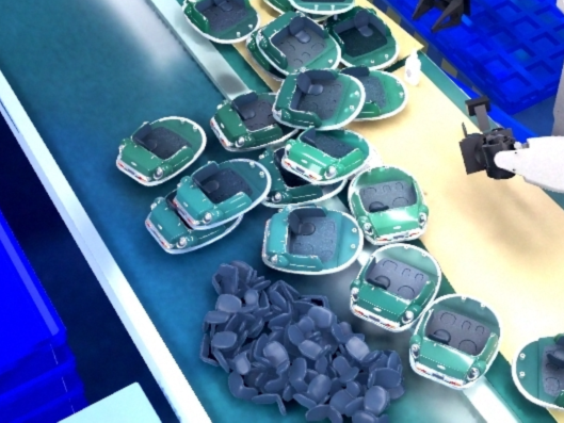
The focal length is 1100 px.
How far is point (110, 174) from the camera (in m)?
2.317
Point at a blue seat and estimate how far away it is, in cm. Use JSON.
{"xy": [219, 341], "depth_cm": 197.5}
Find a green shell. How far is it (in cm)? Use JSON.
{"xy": [336, 236], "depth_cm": 211.6}
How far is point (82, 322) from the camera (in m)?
2.911
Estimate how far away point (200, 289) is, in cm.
211.1
